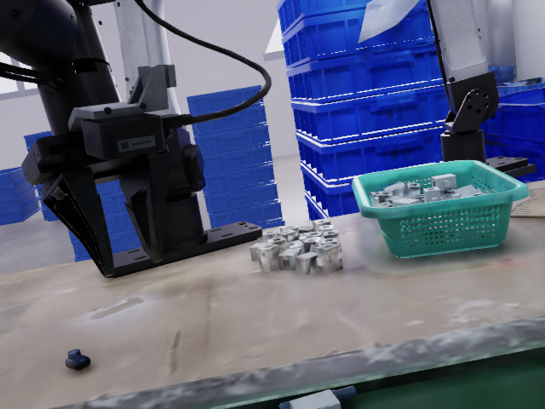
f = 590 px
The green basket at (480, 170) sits 68 cm from the camera.
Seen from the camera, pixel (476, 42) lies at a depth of 85 cm.
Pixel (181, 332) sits 48 cm from the camera.
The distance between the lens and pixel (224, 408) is 35 cm.
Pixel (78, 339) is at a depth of 50 cm.
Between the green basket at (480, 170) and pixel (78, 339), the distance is 46 cm.
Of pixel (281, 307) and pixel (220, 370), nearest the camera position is pixel (220, 370).
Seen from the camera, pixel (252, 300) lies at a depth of 53 cm.
